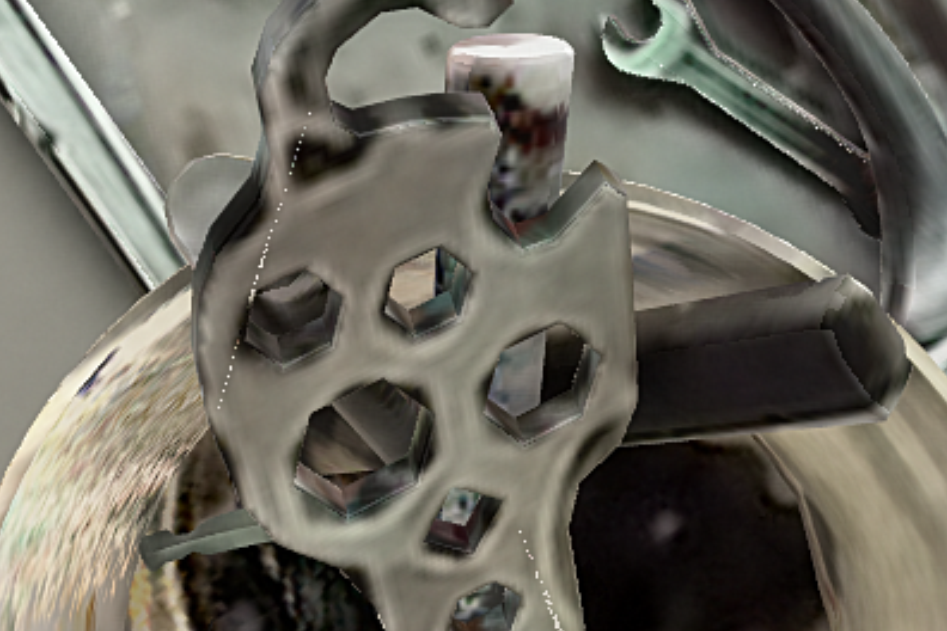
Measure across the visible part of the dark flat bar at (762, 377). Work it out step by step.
Physical span ~ 1.6 cm
Opposite edges: (754, 289), (767, 432)
Apparent span = sqrt((767 - 754)**2 + (432 - 289)**2) = 144 px
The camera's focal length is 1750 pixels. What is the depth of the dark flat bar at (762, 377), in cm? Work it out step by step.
Depth = focal length * physical span / apparent span = 1750 * 1.6 / 144 = 19.4 cm
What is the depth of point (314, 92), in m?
0.159
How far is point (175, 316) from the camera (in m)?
0.196
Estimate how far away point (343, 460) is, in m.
0.254
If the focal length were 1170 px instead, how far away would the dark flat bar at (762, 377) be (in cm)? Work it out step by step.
Depth = focal length * physical span / apparent span = 1170 * 1.6 / 144 = 13.0 cm
